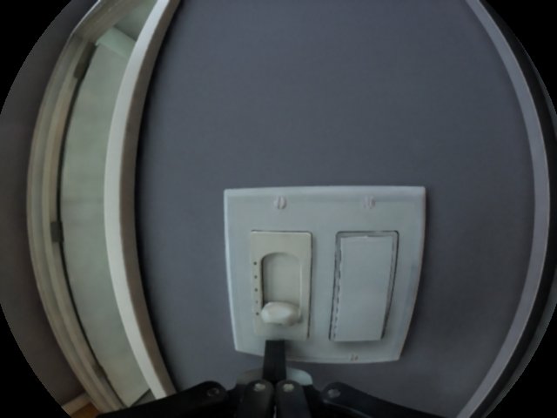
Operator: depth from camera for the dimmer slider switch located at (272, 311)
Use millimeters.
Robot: Close to 102 mm.
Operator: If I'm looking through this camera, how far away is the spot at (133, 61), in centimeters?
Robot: Around 13.8 cm.
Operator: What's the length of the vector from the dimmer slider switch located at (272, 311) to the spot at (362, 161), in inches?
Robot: About 3.7 in apart.
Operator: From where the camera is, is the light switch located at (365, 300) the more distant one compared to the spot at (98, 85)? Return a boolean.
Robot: false
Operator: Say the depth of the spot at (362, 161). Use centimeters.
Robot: It's 10.0 cm away.
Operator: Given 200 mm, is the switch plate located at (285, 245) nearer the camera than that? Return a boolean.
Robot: true
